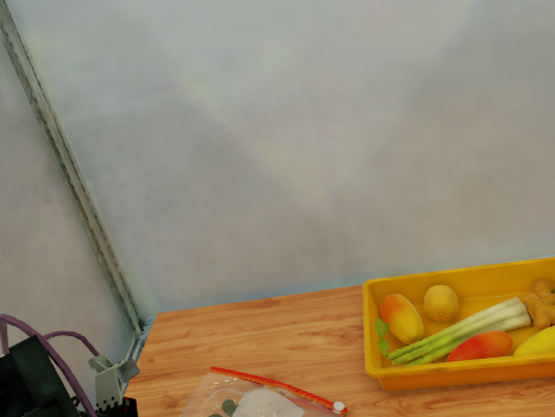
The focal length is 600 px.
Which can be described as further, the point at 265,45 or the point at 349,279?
the point at 349,279

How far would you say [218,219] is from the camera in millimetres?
1233

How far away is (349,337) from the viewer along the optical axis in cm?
111.6

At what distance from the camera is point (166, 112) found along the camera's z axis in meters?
1.129

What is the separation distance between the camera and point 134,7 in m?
1.042

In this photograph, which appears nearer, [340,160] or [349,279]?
[340,160]

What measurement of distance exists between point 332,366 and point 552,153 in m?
0.574

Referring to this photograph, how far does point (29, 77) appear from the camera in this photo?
1074mm

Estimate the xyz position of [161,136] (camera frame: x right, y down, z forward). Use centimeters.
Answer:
(-22.4, -13.9, 115.3)

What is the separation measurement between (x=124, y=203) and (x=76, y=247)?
0.130m

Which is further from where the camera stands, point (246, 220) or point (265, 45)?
point (246, 220)

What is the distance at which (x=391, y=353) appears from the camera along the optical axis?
100.8 cm

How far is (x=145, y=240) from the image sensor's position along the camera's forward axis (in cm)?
126.8

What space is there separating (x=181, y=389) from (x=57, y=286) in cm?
29.2

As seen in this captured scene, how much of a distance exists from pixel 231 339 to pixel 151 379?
0.560 ft

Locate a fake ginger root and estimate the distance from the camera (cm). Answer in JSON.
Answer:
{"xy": [547, 301], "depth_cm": 103.2}

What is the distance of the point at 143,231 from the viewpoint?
4.123 feet

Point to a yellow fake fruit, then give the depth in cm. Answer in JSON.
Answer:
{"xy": [434, 299], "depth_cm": 107.5}

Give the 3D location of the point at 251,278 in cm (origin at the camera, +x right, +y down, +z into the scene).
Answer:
(-5.7, 15.3, 129.9)
